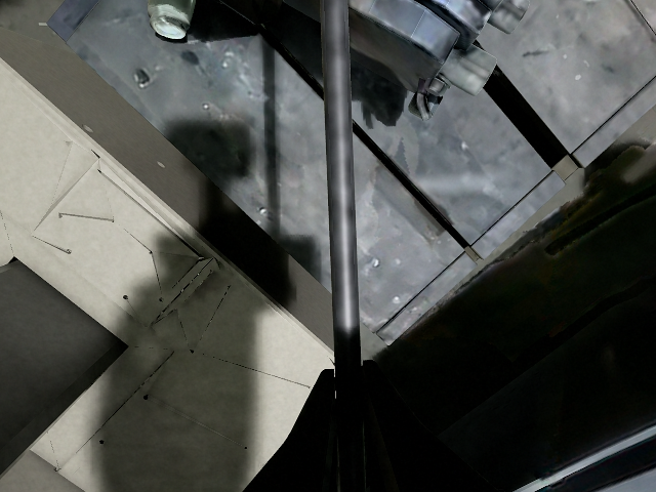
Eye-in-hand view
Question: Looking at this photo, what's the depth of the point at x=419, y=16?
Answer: 13.8 cm.

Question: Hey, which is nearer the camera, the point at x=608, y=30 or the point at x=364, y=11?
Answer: The point at x=364, y=11.

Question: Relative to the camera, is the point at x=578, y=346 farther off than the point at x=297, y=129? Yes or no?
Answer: Yes.

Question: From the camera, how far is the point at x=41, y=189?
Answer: 36.6 cm.

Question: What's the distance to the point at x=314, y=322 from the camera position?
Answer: 41.9 cm.

